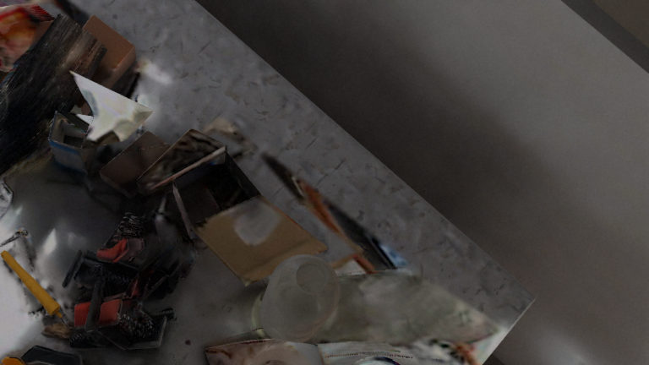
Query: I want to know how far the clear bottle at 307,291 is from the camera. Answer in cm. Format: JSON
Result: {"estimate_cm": 93}
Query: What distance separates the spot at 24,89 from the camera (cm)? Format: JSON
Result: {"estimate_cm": 108}
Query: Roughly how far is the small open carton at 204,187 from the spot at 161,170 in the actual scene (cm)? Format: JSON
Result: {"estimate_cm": 6}
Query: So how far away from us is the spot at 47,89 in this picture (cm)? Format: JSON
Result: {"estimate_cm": 109}
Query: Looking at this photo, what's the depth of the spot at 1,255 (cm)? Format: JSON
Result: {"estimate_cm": 111}
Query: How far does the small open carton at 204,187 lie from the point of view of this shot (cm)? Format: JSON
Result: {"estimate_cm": 116}
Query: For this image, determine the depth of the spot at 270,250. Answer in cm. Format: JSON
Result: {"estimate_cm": 110}
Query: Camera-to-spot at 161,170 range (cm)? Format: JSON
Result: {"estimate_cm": 112}
